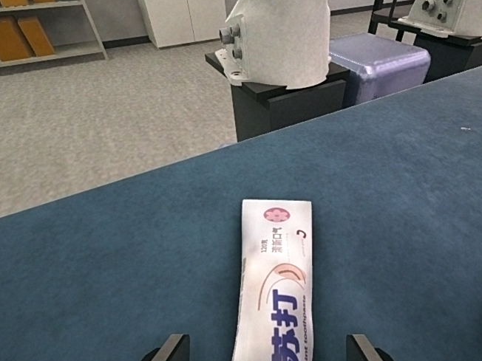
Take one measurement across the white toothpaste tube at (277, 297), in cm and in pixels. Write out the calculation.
True size ≈ 3.8 cm
Edges: (240, 297), (311, 298)
Size in pixels = sqrt((311 - 240)^2 + (298 - 297)^2) = 71 px
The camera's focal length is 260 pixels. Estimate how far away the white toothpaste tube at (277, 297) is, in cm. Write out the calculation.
Depth = focal length * true size / size in pixels = 260 * 3.8 / 71 = 13.9 cm
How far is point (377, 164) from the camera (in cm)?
25.0
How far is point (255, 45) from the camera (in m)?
0.345
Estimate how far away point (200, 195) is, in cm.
22.0
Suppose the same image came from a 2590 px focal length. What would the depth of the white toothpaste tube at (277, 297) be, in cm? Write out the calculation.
Depth = focal length * true size / size in pixels = 2590 * 3.8 / 71 = 138.6 cm
